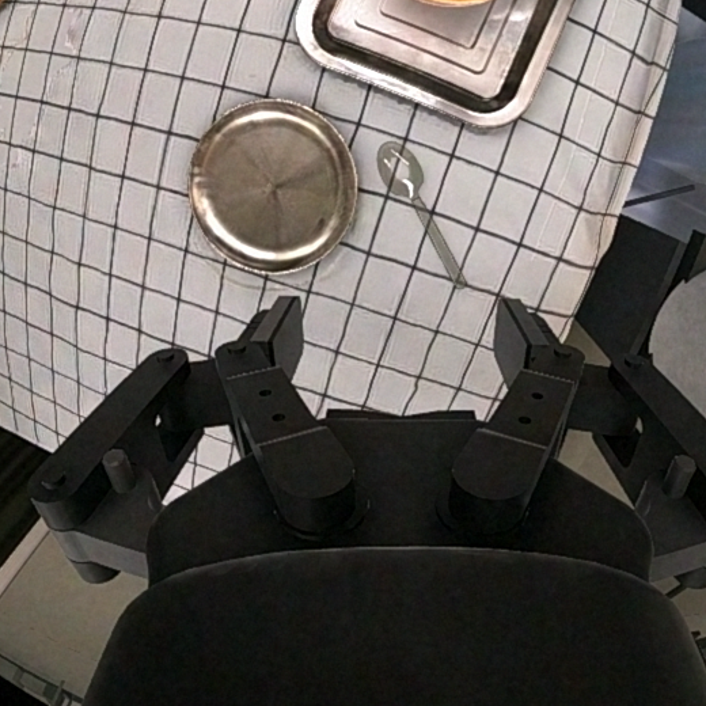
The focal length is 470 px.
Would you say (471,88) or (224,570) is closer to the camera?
(224,570)

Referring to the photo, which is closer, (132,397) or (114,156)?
(132,397)

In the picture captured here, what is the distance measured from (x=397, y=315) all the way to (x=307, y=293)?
7.8 centimetres

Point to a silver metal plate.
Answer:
[281, 160]

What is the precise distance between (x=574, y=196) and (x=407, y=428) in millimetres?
320

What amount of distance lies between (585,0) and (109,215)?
44.5 cm

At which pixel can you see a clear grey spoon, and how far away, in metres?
(447, 259), 0.361 metres

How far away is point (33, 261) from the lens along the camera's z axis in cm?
39.9

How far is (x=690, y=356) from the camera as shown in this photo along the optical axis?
0.314 meters

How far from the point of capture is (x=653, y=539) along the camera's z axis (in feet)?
0.213

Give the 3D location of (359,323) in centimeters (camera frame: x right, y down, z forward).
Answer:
(0.5, -2.5, 39.6)

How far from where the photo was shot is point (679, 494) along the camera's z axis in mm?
71

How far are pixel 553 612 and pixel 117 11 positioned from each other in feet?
1.484

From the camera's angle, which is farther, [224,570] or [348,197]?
[348,197]

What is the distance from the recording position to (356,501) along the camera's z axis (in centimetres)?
7.2

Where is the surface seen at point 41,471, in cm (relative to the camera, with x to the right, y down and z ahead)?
(-5.9, 2.4, 7.4)

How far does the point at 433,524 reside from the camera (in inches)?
2.66

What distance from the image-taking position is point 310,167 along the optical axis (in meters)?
0.337

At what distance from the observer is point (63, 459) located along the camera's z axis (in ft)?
0.254
